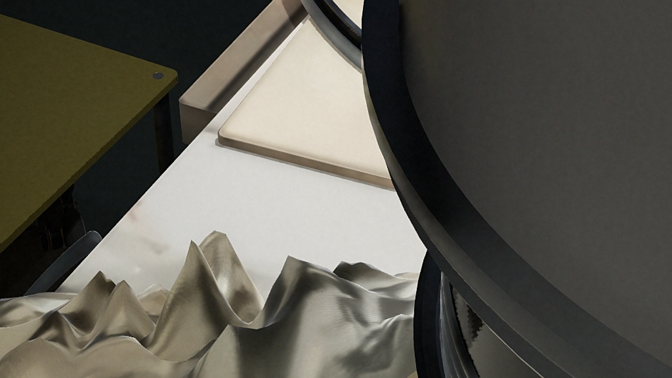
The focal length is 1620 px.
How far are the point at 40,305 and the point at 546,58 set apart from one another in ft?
1.747

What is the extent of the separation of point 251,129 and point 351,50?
9.3 cm

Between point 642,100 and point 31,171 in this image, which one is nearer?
point 642,100

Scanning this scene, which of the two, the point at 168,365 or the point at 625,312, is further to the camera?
the point at 168,365

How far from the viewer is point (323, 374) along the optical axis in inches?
25.19

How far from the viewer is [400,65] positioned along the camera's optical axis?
0.462 m

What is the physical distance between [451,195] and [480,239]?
18 mm

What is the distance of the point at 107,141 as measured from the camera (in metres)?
1.718

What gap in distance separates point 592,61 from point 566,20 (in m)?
0.011

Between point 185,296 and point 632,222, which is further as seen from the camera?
point 185,296

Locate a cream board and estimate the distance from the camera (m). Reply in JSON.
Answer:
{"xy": [291, 118], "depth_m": 0.973}

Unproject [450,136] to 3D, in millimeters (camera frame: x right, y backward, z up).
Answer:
(29, -416, 14)

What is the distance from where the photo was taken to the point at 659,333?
36.6 cm

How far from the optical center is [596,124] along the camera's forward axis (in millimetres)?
352

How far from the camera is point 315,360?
2.122 ft

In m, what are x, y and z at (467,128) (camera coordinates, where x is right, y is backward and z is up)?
(0.033, -0.404, 0.015)

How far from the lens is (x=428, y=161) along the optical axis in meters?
0.428

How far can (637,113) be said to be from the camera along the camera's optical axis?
0.339 meters
